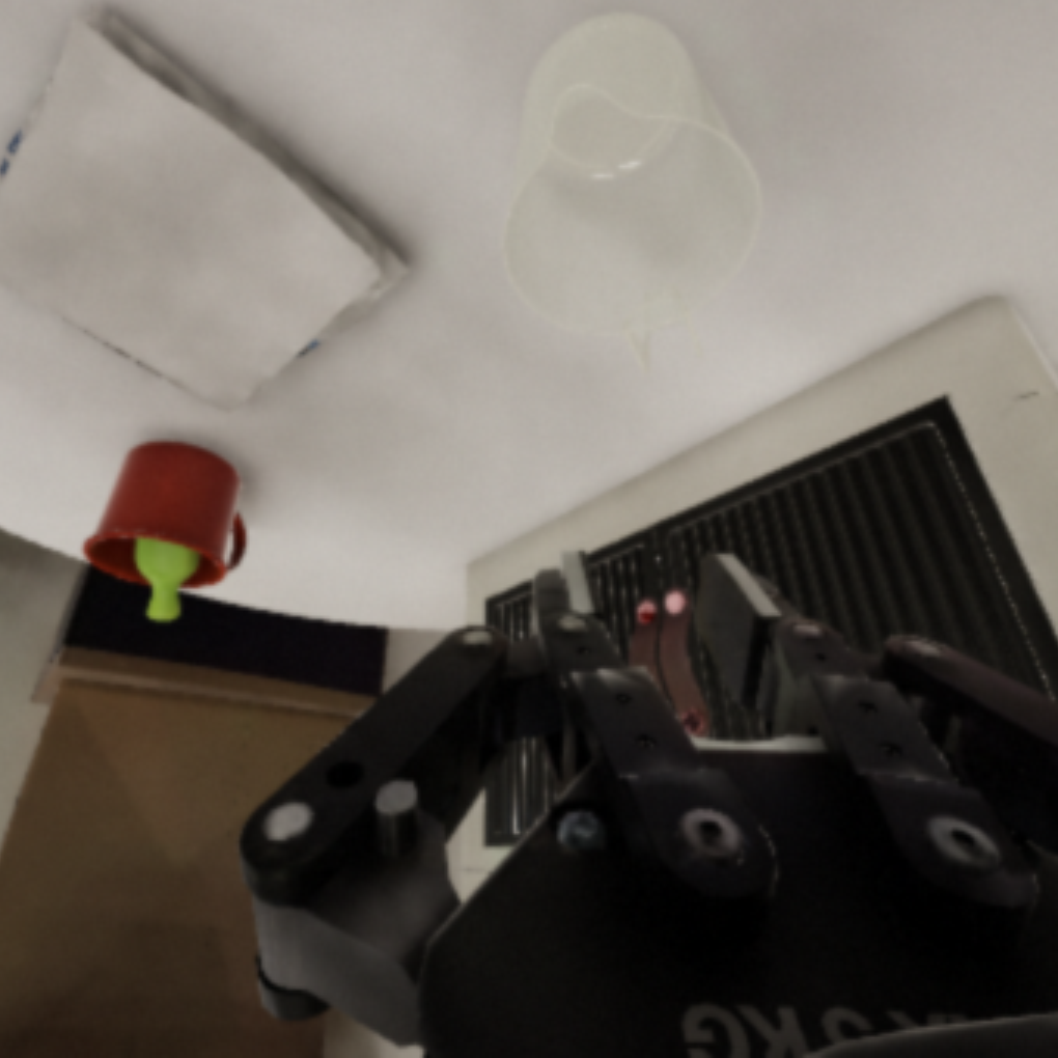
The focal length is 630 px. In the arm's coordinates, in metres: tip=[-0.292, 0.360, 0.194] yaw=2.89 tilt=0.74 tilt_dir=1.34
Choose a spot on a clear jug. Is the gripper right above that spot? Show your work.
Clear jug: pixel (627, 216)
Where the gripper would land: (587, 153)
Error right in the picture ~ 0.017 m
Error up in the picture ~ -0.012 m
Picture right, in the arm's axes = (cos(yaw), sin(yaw)) = (cos(2.89), sin(2.89)) = (-0.969, 0.249)
Picture up, in the arm's axes = (-sin(yaw), cos(yaw)) = (-0.249, -0.969)
Move = error right * picture right + error up * picture up = 0.017 * (-0.969, 0.249) + (-0.012) * (-0.249, -0.969) = (-0.013, 0.016) m
Goal = tip + move = (-0.292, 0.360) + (-0.013, 0.016) = (-0.305, 0.376) m
Distance to move = sqrt((-0.013)**2 + 0.016**2) = 0.021 m
Lined up (within 0.02 m)? 0.021 >= 0.02, so no
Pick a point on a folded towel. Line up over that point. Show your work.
Folded towel: pixel (244, 222)
Where the gripper would land: (587, 153)
Error right in the picture ~ -0.148 m
Error up in the picture ~ -0.020 m
Picture right, in the arm's axes = (cos(yaw), sin(yaw)) = (cos(2.89), sin(2.89)) = (-0.969, 0.249)
Picture up, in the arm's axes = (-sin(yaw), cos(yaw)) = (-0.249, -0.969)
Move = error right * picture right + error up * picture up = -0.148 * (-0.969, 0.249) + (-0.020) * (-0.249, -0.969) = (0.148, -0.017) m
Goal = tip + move = (-0.292, 0.360) + (0.148, -0.017) = (-0.144, 0.343) m
Distance to move = sqrt(0.148**2 + (-0.017)**2) = 0.149 m
Lined up to begin with (within 0.02 m)? 0.149 >= 0.02, so no
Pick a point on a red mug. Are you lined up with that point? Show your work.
Red mug: pixel (197, 499)
Where the gripper would land: (587, 153)
Error right in the picture ~ -0.244 m
Error up in the picture ~ -0.218 m
Picture right, in the arm's axes = (cos(yaw), sin(yaw)) = (cos(2.89), sin(2.89)) = (-0.969, 0.249)
Picture up, in the arm's axes = (-sin(yaw), cos(yaw)) = (-0.249, -0.969)
Move = error right * picture right + error up * picture up = -0.244 * (-0.969, 0.249) + (-0.218) * (-0.249, -0.969) = (0.291, 0.150) m
Goal = tip + move = (-0.292, 0.360) + (0.291, 0.150) = (-0.001, 0.510) m
Distance to move = sqrt(0.291**2 + 0.150**2) = 0.327 m
Lined up (within 0.02 m)? 0.327 >= 0.02, so no
